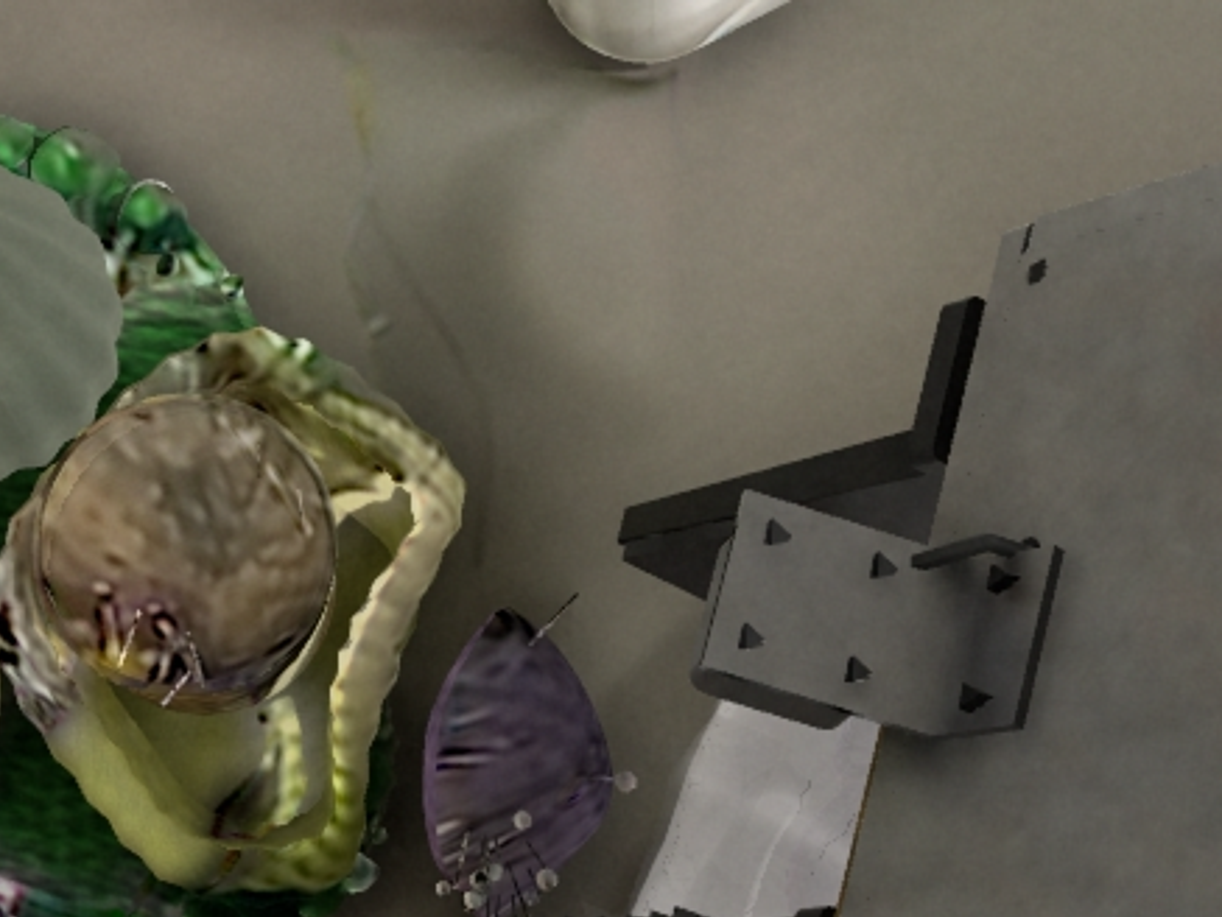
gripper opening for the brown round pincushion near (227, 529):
5 centimeters
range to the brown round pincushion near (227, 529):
67 centimeters
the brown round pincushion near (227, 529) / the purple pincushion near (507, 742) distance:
6 centimeters
